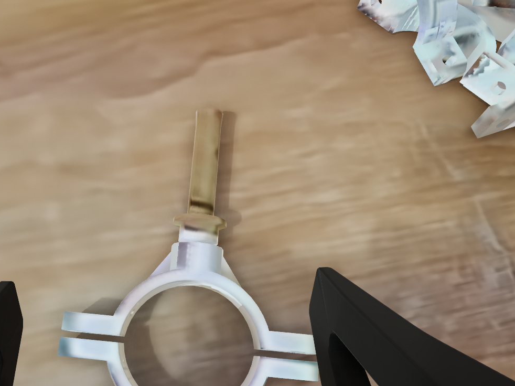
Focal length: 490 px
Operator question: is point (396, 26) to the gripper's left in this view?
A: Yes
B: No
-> B
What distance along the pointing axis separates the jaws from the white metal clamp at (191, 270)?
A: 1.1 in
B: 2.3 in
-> B
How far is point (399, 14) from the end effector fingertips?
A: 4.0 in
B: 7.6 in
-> B
